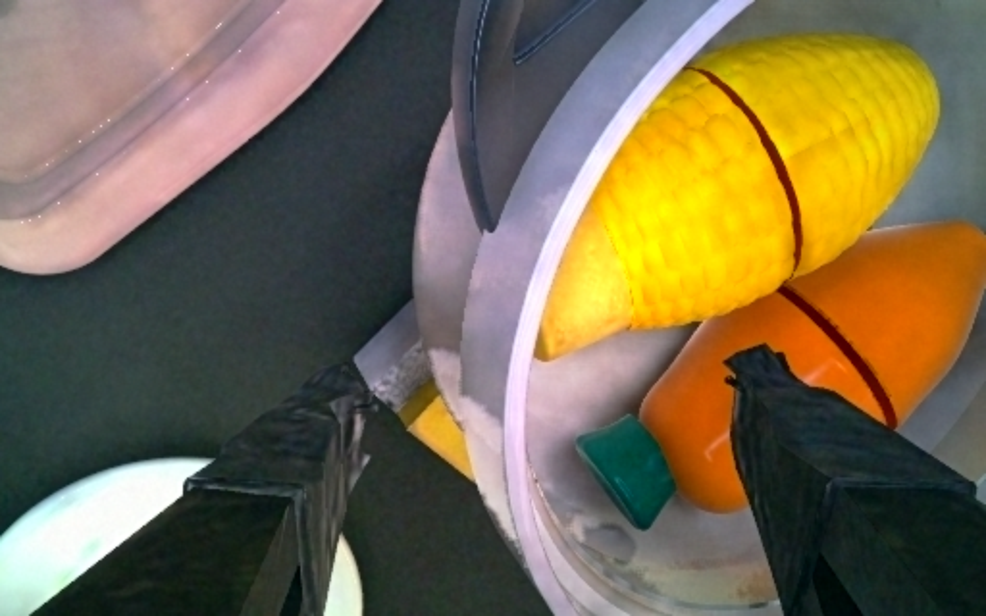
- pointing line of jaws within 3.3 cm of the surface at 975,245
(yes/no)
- no
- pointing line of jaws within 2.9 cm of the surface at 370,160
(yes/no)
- no
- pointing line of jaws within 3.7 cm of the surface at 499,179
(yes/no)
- yes
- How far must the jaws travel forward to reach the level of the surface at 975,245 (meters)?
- roughly 0.058 m
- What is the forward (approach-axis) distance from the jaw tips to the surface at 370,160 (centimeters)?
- roughly 13.3 cm
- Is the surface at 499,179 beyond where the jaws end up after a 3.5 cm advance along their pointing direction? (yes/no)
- no
